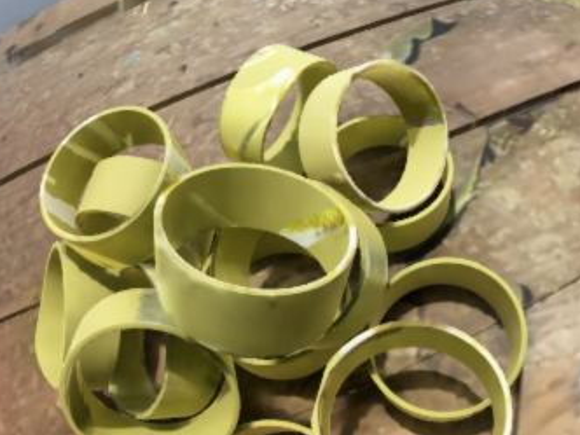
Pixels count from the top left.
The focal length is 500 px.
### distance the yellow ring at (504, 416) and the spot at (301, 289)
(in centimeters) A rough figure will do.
6

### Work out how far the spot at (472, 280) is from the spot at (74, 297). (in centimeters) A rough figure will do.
13

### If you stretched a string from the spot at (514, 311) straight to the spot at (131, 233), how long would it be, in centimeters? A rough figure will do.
12

